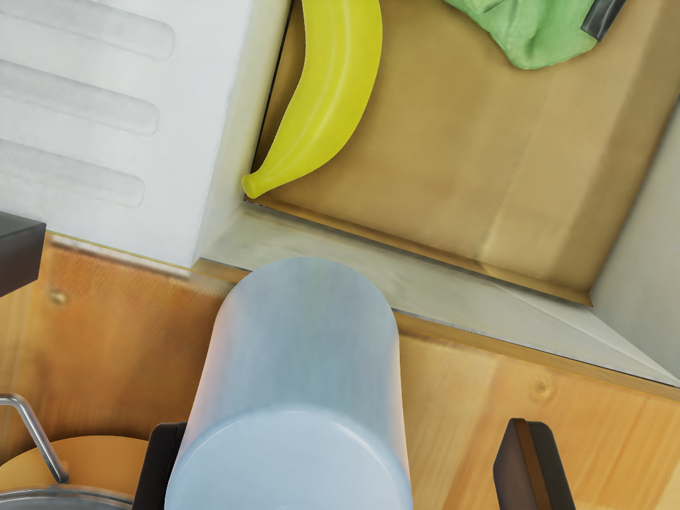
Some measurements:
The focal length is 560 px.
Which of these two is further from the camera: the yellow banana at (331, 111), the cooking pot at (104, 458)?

the yellow banana

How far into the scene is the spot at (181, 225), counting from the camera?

6 inches

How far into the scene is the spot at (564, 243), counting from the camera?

9 inches

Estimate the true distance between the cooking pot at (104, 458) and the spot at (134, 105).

3 inches

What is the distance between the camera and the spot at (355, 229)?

9 inches

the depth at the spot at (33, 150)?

5 inches

